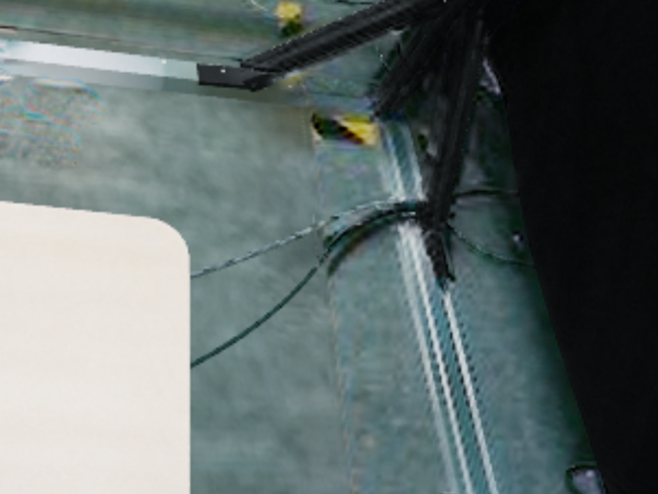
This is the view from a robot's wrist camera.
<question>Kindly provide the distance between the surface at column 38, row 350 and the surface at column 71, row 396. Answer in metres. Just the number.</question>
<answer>0.029</answer>
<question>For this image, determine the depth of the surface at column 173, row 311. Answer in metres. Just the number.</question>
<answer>0.381</answer>
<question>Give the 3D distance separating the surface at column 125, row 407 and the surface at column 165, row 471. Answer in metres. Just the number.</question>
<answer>0.036</answer>
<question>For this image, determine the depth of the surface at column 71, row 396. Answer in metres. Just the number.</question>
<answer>0.338</answer>
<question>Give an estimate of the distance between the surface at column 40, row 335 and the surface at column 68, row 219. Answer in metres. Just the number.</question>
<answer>0.071</answer>
